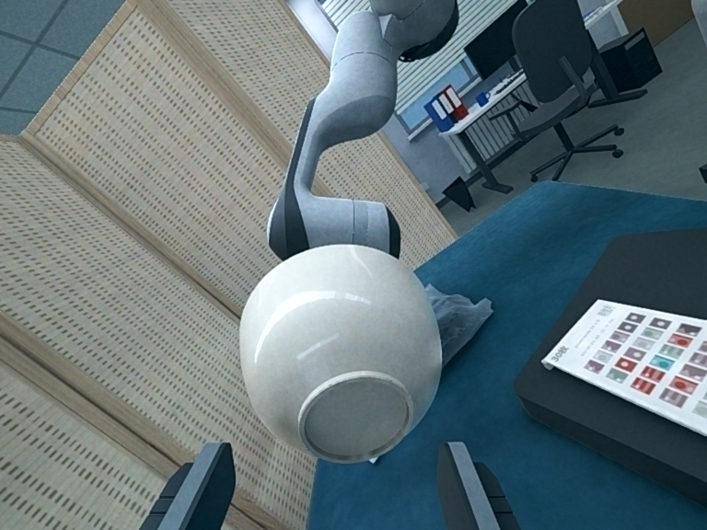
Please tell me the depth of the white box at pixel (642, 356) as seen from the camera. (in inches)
Roughly 10.7 in.
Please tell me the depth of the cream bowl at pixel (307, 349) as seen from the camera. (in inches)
Roughly 4.9 in.
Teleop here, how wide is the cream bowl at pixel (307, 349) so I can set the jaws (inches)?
Best guess: 3.7 in.
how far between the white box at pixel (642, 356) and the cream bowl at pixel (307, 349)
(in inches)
12.4 in
